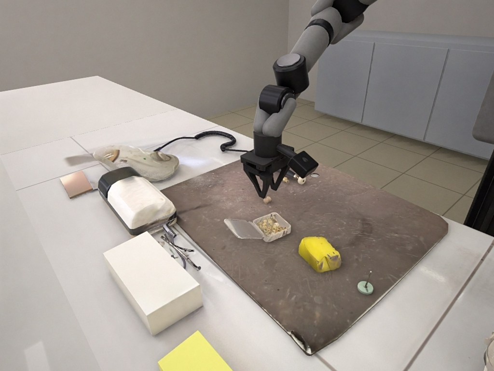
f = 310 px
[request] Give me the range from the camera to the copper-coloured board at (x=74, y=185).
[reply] 791 mm
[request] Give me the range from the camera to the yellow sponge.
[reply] 536 mm
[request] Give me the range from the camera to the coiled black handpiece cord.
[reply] 1041 mm
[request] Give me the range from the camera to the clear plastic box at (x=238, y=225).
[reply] 591 mm
